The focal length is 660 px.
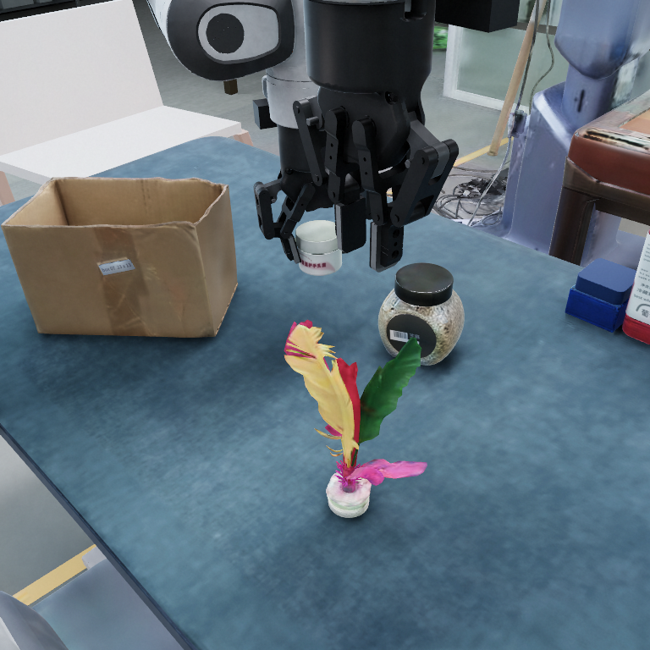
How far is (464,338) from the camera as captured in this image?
809 millimetres

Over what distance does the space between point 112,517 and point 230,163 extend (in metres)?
0.826

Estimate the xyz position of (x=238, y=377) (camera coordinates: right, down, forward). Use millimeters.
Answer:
(-100, 60, 763)

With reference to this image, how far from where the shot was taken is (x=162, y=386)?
0.753 m

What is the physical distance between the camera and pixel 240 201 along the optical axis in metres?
1.137

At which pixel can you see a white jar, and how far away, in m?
[327, 259], 0.756 m

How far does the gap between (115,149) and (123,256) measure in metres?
1.546

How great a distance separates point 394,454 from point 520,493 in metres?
0.124

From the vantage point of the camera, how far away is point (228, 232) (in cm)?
84.6

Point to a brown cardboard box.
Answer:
(165,252)

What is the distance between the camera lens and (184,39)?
22.33 inches

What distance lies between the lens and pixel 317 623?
1.706 ft

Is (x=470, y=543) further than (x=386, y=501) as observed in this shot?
No

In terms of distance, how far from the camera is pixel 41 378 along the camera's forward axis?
770 millimetres

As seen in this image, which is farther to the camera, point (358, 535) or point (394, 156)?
point (358, 535)

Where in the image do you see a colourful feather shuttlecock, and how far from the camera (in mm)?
[345,493], 596 mm

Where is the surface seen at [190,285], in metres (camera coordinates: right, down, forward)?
(-0.159, -0.046, 0.778)

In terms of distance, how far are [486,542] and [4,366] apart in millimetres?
583

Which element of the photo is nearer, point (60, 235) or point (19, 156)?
point (60, 235)

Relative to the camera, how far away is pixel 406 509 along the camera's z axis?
0.606m
